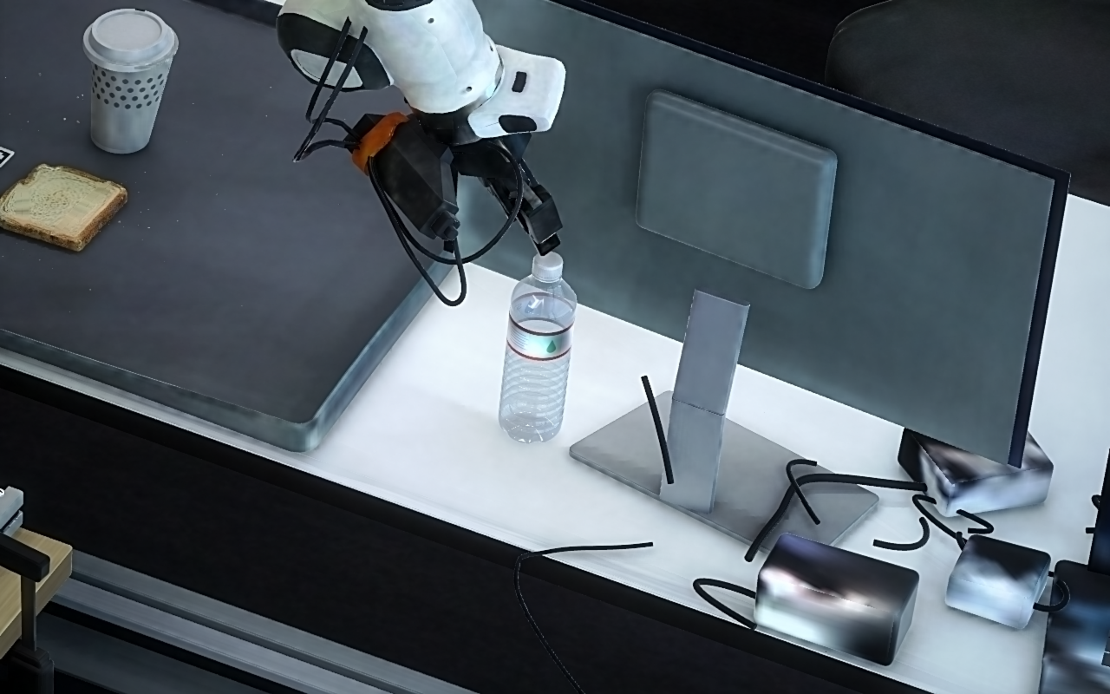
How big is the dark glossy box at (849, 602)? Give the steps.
True size ≈ 14.2 cm
Endpoints: (758, 576), (912, 621)
Apparent size = √((912 - 758)² + (621 - 576)²) = 160 px
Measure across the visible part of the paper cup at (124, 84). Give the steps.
True size ≈ 7.1 cm
Endpoints: (91, 74), (161, 96)
Apparent size = √((161 - 91)² + (96 - 74)²) = 73 px
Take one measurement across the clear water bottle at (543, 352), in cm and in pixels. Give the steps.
True size ≈ 5.8 cm
Endpoints: (505, 348), (570, 355)
Apparent size = √((570 - 505)² + (355 - 348)²) = 65 px
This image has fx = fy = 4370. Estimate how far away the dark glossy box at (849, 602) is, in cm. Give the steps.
Distance from the camera = focal length × true size / apparent size = 4370 × 14.2 / 160 = 387.8 cm
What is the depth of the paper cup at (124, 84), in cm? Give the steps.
Distance from the camera = focal length × true size / apparent size = 4370 × 7.1 / 73 = 425.0 cm
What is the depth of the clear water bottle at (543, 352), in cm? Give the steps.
Distance from the camera = focal length × true size / apparent size = 4370 × 5.8 / 65 = 389.9 cm
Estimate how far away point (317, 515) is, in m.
5.003
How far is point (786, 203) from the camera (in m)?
3.747
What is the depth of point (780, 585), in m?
3.759
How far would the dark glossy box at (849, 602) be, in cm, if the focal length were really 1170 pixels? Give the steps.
Distance from the camera = focal length × true size / apparent size = 1170 × 14.2 / 160 = 103.8 cm
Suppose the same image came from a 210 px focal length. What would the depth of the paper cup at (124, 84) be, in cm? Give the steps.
Distance from the camera = focal length × true size / apparent size = 210 × 7.1 / 73 = 20.4 cm
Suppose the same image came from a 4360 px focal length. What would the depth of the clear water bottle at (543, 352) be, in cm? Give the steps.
Distance from the camera = focal length × true size / apparent size = 4360 × 5.8 / 65 = 389.0 cm
